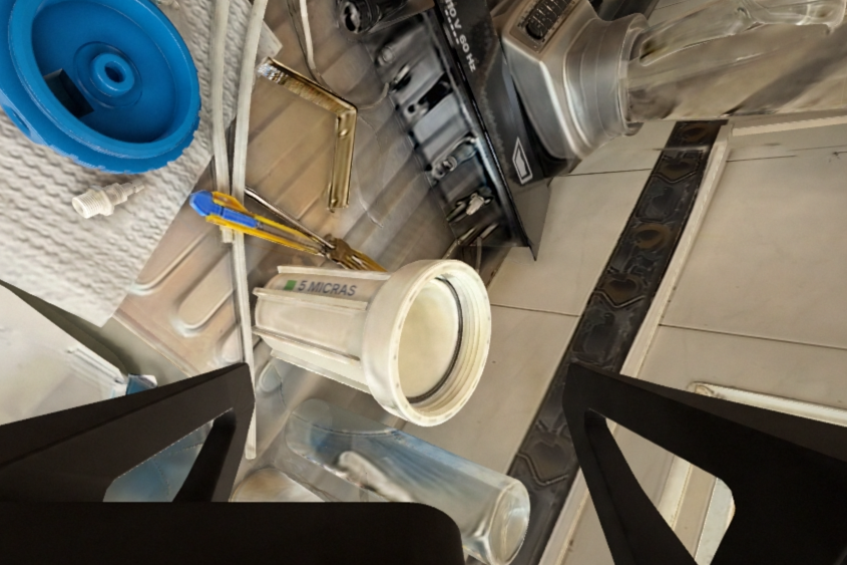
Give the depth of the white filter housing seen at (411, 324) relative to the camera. approx. 37.0 centimetres
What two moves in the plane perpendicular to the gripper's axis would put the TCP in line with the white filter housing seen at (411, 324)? right by 0.8 centimetres / down by 9.0 centimetres
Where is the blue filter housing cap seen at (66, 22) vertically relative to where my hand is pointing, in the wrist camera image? up by 11.3 centimetres
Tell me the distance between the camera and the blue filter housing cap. approx. 24.6 centimetres
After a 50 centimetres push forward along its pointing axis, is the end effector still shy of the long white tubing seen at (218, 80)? no
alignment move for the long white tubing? left by 13.7 centimetres / up by 8.9 centimetres
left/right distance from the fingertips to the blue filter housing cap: left by 18.8 centimetres
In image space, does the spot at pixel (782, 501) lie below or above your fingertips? below
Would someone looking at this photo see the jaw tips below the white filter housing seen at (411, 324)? yes
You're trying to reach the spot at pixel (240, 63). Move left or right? left
